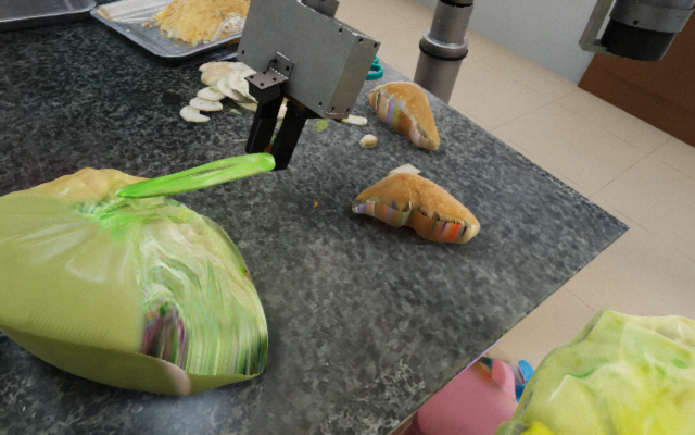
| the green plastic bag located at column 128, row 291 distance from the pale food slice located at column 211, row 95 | 46.3 cm. |
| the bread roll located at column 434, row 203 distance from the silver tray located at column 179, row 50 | 60.4 cm. |
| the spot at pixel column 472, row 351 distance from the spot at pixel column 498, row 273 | 11.3 cm. |
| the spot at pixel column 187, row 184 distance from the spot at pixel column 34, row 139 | 37.6 cm. |
